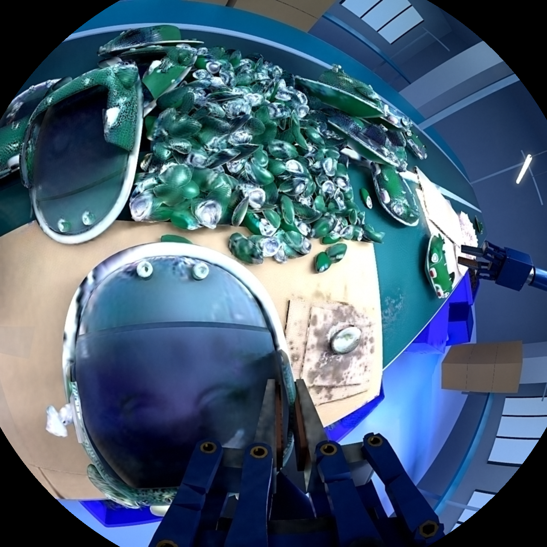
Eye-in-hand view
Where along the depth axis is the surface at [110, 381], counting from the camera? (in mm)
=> 82 mm
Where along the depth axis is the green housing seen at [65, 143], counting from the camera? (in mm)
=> 108 mm
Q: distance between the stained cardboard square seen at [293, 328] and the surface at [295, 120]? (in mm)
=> 247 mm
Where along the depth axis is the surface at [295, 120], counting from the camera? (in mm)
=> 216 mm
